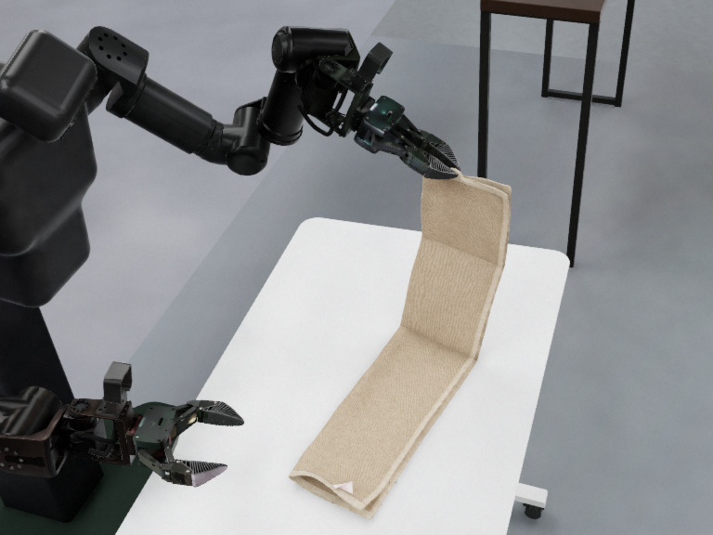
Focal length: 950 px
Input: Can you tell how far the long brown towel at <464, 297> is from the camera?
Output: 1.72 meters
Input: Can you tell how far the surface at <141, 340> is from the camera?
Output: 3.03 meters
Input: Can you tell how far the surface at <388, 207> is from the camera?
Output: 3.49 meters
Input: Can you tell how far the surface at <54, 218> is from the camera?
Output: 1.55 meters
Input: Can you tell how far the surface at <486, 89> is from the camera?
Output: 2.86 meters
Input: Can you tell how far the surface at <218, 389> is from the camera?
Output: 1.75 meters
